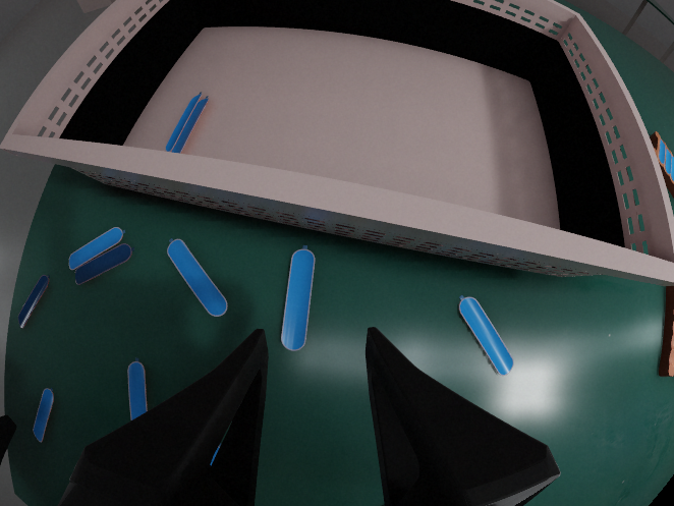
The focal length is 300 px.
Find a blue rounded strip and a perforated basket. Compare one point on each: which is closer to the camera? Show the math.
Blue rounded strip: at (293, 333), depth ≈ 16.4 cm
Perforated basket: at (381, 128), depth ≈ 21.5 cm
Comparison: 16.4 < 21.5
Answer: blue rounded strip
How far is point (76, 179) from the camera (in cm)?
20.8
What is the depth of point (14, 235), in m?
0.94
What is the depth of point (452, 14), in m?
0.22
